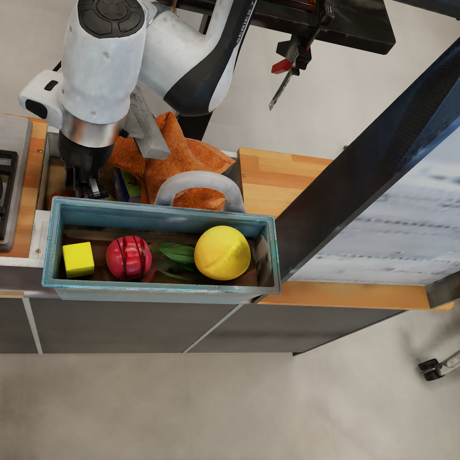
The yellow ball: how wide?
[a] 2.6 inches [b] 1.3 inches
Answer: [a]
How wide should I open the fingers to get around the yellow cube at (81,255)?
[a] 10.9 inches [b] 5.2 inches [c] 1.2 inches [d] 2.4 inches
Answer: [c]
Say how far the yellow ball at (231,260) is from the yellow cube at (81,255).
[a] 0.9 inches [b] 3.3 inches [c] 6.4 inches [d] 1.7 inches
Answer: [c]
